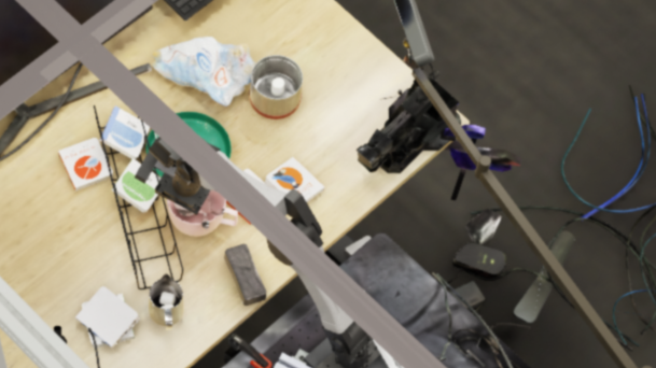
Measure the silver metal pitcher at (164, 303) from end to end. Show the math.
Physical size ≈ 9.2 cm
Opposite edges: (152, 318), (180, 286)
Size in pixels = √((180 - 152)² + (318 - 286)²) = 43 px
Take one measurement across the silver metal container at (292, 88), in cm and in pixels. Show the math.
Physical size ≈ 14.2 cm
Opposite edges: (273, 119), (278, 54)
Size in pixels = √((278 - 273)² + (119 - 54)²) = 65 px
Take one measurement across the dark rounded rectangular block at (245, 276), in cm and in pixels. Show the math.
Physical size ≈ 12.9 cm
Opposite edges: (233, 247), (256, 302)
Size in pixels = √((256 - 233)² + (302 - 247)²) = 60 px
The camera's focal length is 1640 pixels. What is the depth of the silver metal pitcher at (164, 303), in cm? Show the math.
Depth = focal length × physical size / size in pixels = 1640 × 9.2 / 43 = 350.9 cm
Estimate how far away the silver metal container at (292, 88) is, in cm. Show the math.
Depth = focal length × physical size / size in pixels = 1640 × 14.2 / 65 = 358.3 cm
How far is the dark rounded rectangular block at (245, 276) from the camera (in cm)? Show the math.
Depth = focal length × physical size / size in pixels = 1640 × 12.9 / 60 = 352.6 cm
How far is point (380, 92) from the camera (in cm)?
368.9
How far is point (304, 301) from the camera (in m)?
3.507
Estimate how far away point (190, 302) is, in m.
3.443
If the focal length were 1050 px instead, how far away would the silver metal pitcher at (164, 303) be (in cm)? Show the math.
Depth = focal length × physical size / size in pixels = 1050 × 9.2 / 43 = 224.7 cm
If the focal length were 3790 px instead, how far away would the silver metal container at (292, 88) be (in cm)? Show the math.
Depth = focal length × physical size / size in pixels = 3790 × 14.2 / 65 = 828.0 cm
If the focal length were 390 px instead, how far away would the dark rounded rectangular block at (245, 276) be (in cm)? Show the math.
Depth = focal length × physical size / size in pixels = 390 × 12.9 / 60 = 83.8 cm
